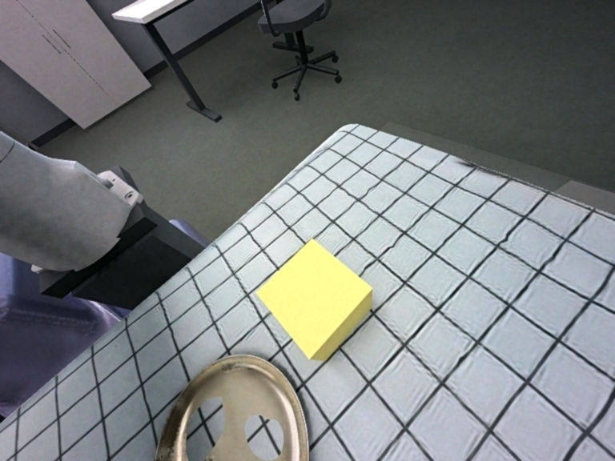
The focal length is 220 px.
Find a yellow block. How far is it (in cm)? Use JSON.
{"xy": [303, 302], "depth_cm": 17.9}
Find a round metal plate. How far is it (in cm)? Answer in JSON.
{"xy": [232, 383], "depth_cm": 22.2}
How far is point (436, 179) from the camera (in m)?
0.290
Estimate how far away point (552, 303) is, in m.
0.198
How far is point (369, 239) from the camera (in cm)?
27.0
